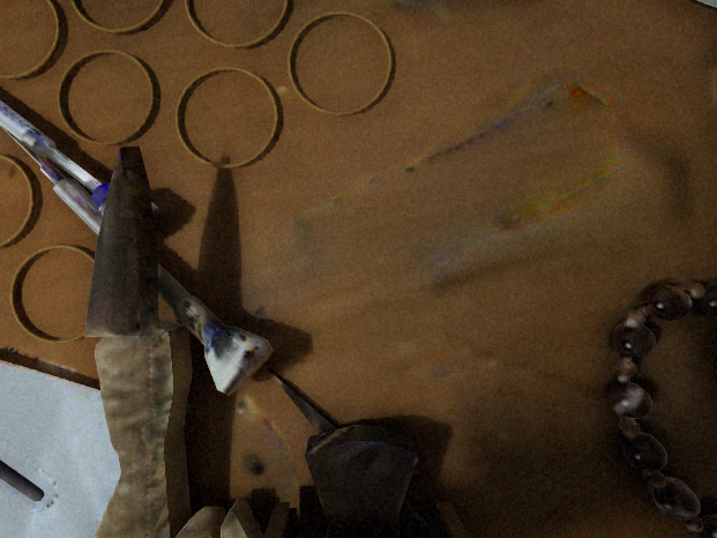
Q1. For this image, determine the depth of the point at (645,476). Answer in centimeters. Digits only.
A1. 10.8

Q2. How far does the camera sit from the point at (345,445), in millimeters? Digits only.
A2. 95

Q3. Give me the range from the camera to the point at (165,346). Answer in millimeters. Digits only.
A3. 87

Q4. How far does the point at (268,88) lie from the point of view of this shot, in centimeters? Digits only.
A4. 10.3

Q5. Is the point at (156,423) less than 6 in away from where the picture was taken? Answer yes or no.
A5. Yes

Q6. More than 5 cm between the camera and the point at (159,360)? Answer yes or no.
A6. Yes

